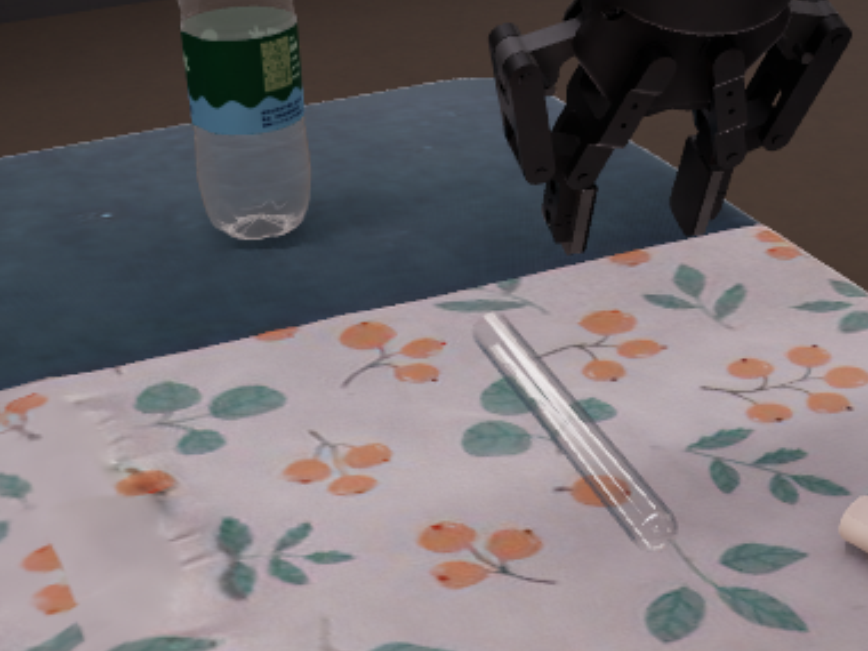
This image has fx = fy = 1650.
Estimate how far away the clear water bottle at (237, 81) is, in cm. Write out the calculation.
Actual size ≈ 6.2 cm
Edges: (187, 86), (300, 76)
Apparent size = √((300 - 187)² + (86 - 76)²) = 113 px
Depth = focal length × actual size / apparent size = 1650 × 6.2 / 113 = 90.5 cm
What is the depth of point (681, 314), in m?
0.85
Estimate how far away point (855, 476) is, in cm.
70.8
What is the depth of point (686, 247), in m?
0.92
